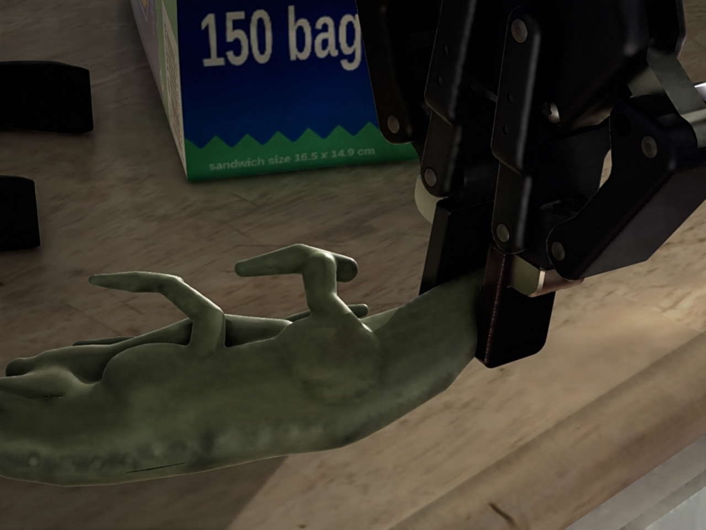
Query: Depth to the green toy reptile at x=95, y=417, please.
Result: 22 in
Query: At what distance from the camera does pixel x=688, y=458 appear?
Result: 27 in
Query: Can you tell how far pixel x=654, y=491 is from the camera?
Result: 27 in
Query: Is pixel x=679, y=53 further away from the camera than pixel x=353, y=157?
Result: no
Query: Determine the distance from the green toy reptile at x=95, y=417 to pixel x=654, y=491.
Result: 8 in
